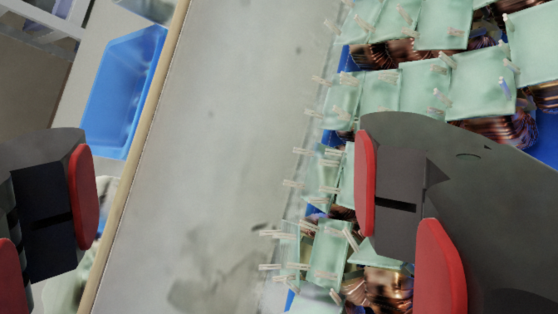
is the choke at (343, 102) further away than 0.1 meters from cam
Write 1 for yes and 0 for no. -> 1
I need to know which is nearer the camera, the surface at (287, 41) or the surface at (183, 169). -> the surface at (183, 169)
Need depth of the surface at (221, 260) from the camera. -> about 0.308 meters
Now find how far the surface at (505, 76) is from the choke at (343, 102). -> about 0.084 meters
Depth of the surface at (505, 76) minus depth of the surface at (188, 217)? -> about -0.085 meters
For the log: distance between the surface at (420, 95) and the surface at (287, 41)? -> about 0.125 meters
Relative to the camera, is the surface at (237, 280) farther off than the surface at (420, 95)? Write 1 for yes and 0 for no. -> 1
